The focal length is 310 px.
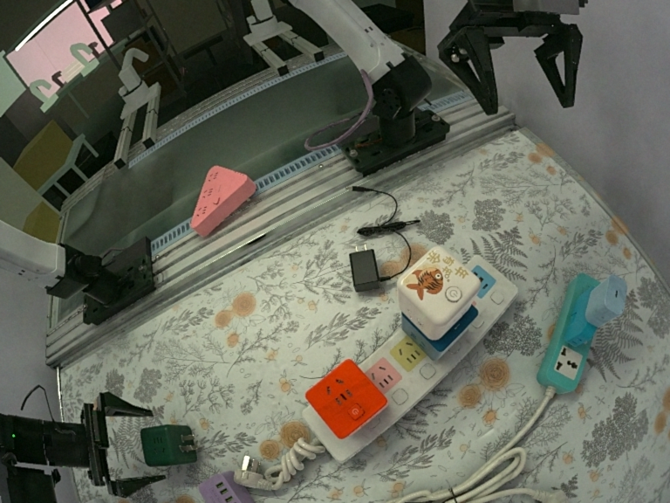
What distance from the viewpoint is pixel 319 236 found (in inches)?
18.53

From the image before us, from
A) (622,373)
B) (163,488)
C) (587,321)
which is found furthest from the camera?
(163,488)

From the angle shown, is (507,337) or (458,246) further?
(458,246)

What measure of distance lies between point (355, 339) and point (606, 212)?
18.93 inches

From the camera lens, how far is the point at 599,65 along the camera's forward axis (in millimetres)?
278

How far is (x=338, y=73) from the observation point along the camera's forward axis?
0.714 meters

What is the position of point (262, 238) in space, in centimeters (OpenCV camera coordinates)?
(-12.1, -2.1, 49.7)

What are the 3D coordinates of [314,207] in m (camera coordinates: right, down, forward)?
(-0.034, -0.072, 0.498)

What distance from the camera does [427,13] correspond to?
1.893ft

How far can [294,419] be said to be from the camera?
13.47 inches

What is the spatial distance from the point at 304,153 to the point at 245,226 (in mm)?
187

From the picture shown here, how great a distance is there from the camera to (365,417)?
0.252 meters

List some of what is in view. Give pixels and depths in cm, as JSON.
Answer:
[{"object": "red plug adapter", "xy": [345, 403], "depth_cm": 26.2}, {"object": "pink triangular power strip", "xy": [224, 186], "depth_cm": 51.1}, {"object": "dark green plug adapter", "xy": [162, 442], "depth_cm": 29.4}, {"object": "white cube plug adapter", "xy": [440, 292], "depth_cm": 23.8}, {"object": "teal power strip", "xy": [561, 373], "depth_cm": 27.0}, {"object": "black power adapter", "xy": [365, 268], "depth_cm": 39.8}]

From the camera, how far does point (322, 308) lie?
1.348ft

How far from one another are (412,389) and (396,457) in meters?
0.090

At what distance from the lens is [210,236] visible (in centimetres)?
51.6

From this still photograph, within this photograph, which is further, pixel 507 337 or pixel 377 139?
pixel 377 139

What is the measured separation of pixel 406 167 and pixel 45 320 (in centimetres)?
92.5
